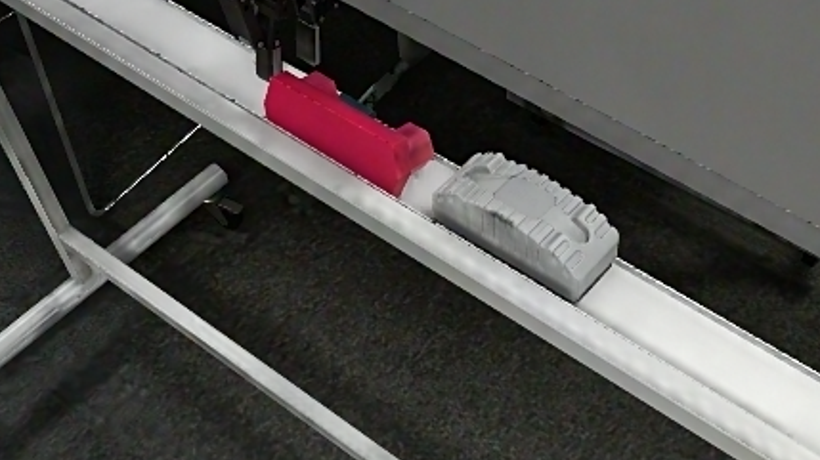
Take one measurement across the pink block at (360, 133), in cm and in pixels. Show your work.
Real size ≈ 14.4 cm
Opposite edges: (269, 79), (419, 169)
Size in the image = √((419 - 269)² + (169 - 79)²) = 175 px
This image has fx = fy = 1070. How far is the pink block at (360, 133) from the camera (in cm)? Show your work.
Depth = focal length · real size / size in the image = 1070 · 14.4 / 175 = 88.0 cm
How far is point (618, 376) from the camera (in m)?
0.750
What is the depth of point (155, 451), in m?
1.506
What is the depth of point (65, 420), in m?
1.539
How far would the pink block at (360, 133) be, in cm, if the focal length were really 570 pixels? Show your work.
Depth = focal length · real size / size in the image = 570 · 14.4 / 175 = 46.9 cm
